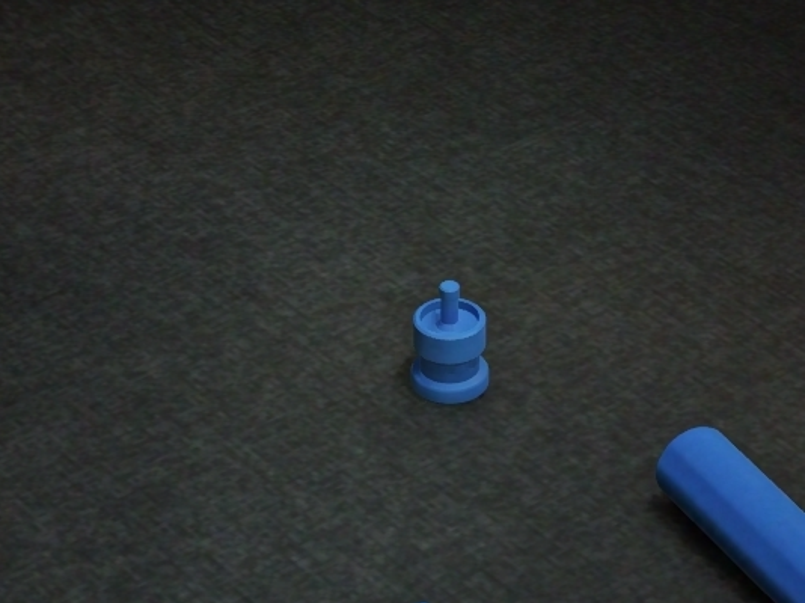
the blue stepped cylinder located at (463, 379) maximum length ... 24mm
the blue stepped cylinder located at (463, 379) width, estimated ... 13mm
